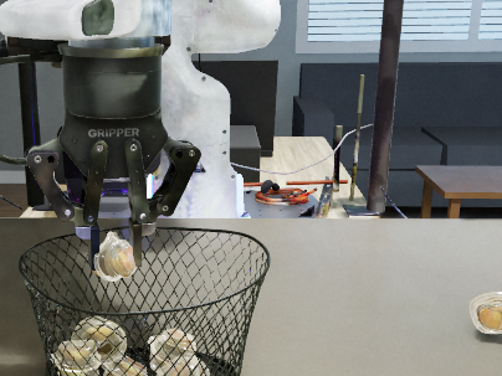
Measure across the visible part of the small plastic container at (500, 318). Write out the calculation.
Actual size: about 3.9 cm
Edge pixels: (489, 293), (499, 333)
Size in pixels = sqrt((499 - 489)^2 + (333 - 293)^2) = 41 px
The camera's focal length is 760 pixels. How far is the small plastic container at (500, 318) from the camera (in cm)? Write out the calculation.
Depth = focal length * actual size / size in pixels = 760 * 3.9 / 41 = 72.3 cm
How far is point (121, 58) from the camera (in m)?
0.532
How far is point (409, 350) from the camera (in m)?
0.680
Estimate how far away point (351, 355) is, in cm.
67.2
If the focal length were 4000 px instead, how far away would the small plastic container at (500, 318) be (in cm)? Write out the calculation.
Depth = focal length * actual size / size in pixels = 4000 * 3.9 / 41 = 380.5 cm
